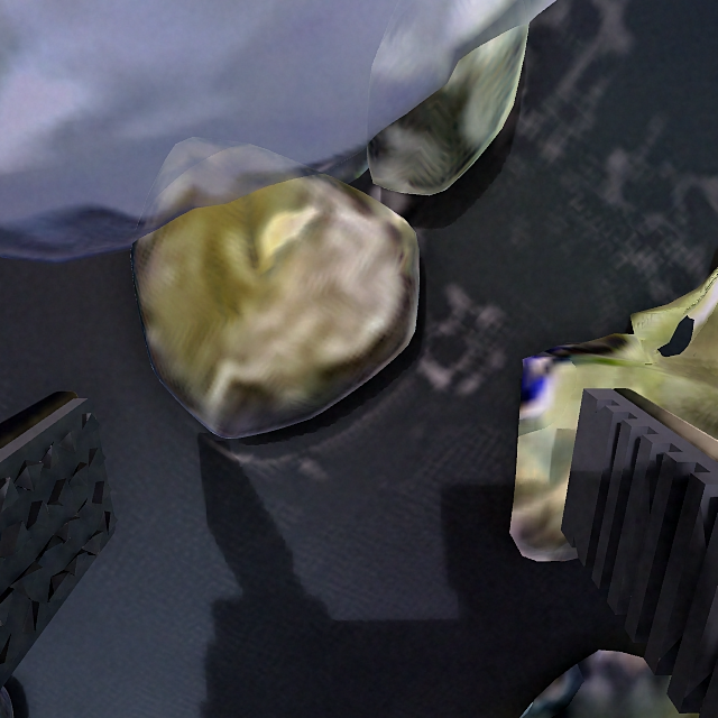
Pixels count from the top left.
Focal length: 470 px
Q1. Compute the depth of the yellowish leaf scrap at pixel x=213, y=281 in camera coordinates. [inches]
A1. 3.1 in

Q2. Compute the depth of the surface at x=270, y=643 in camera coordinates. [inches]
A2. 4.6 in

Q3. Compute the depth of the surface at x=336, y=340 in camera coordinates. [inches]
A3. 3.3 in

